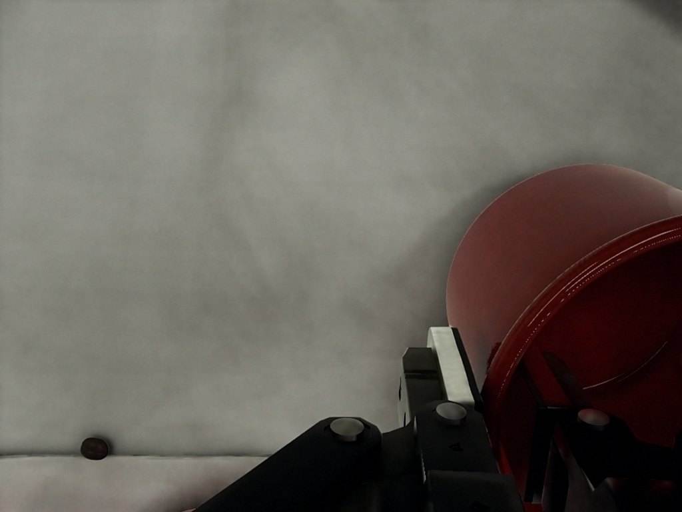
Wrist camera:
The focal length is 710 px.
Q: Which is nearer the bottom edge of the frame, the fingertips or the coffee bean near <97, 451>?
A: the coffee bean near <97, 451>
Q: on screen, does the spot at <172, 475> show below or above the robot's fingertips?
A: below
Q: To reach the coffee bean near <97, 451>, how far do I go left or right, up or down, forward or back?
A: 11.9 centimetres left, 6.8 centimetres down and 6.6 centimetres forward
